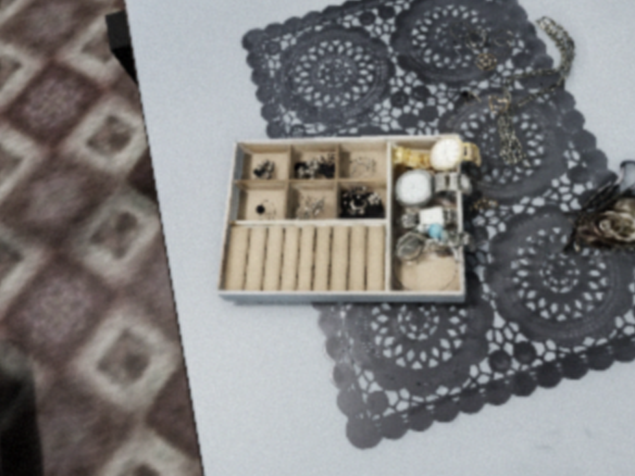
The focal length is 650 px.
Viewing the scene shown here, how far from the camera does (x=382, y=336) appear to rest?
0.574 metres

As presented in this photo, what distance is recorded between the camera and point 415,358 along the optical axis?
56.2cm

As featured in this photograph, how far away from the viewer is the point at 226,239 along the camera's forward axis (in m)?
0.606

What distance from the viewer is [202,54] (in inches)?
28.23

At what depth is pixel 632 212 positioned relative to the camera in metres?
0.561

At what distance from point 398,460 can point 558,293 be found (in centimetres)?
19.6

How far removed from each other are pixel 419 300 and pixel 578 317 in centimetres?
13.7

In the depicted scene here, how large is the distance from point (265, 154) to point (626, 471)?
424 millimetres

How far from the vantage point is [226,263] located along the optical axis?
605 mm

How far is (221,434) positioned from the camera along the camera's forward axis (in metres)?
0.572

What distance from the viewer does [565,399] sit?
1.739 feet

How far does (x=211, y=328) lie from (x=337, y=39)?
0.332 m

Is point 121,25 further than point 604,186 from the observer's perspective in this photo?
Yes

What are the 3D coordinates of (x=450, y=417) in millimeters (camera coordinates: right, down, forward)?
(113, 146, 540)

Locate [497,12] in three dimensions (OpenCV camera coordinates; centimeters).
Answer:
(19.6, -24.6, 66.9)

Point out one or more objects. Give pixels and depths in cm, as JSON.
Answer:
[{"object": "link chain", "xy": [511, 162], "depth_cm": 60.4}, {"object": "dark grey lace mat", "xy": [515, 236], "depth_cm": 58.2}, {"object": "jewelry organizer tray", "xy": [284, 243], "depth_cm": 60.3}]

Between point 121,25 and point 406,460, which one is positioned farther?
point 121,25

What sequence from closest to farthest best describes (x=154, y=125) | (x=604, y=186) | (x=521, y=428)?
1. (x=521, y=428)
2. (x=604, y=186)
3. (x=154, y=125)
